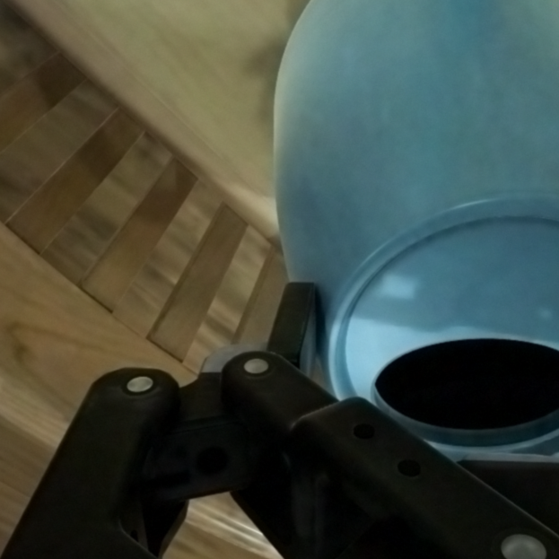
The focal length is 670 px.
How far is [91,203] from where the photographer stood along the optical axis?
1241 mm

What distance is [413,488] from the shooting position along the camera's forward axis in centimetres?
7.9

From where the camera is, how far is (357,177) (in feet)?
0.491

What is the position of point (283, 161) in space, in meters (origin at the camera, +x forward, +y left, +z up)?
(0.202, -0.002, 0.035)

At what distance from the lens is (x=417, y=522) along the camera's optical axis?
75mm

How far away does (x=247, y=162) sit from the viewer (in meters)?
0.348

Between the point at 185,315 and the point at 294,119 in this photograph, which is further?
the point at 185,315

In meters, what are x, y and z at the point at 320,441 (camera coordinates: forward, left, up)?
(0.090, -0.006, -0.022)

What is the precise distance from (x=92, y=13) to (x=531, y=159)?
25.2 cm

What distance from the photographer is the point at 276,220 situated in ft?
1.195

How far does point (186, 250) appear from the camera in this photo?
49.95 inches

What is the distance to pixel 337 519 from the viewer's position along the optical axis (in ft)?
0.322

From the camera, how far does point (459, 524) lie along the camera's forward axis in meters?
0.074

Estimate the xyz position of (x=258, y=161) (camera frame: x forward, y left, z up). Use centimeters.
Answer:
(34.6, 1.0, 6.1)

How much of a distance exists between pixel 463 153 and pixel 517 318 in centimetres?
3.9

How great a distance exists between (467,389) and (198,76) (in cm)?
20.0

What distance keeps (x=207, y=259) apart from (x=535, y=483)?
1.121ft

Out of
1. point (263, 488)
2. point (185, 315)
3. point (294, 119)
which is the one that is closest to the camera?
point (263, 488)

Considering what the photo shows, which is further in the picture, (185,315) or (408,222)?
(185,315)

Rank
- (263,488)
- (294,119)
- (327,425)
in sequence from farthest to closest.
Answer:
(294,119) > (263,488) > (327,425)

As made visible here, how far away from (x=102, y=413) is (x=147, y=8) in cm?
25.5

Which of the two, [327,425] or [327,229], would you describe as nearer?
[327,425]

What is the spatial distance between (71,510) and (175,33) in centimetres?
27.3
